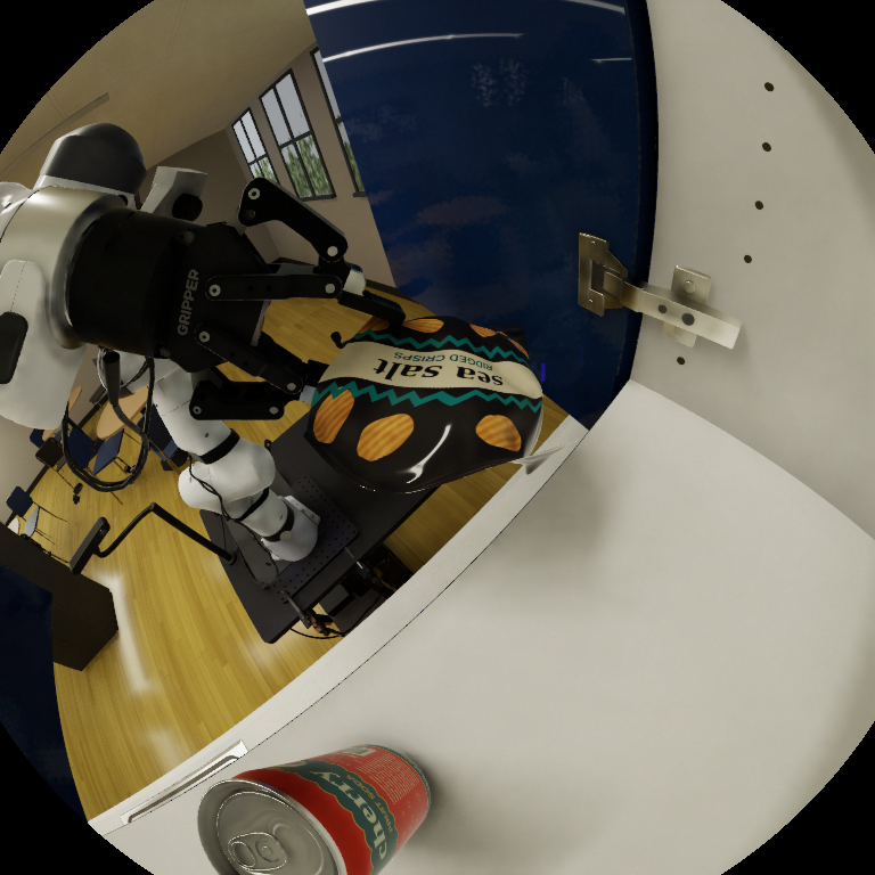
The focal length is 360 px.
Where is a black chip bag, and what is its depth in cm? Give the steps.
Pixel: (392, 435)
Endpoints: (308, 417), (538, 381)
Apparent span = √((538 − 308)² + (417 − 381)²) = 233 px
Actual span ≈ 11.0 cm
Distance = focal length × actual span / apparent span = 360 × 11.0 / 233 = 17.0 cm
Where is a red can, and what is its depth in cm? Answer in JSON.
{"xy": [318, 807], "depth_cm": 5.8}
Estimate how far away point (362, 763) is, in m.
0.099
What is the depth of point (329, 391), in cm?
16.2
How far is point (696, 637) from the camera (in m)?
0.134
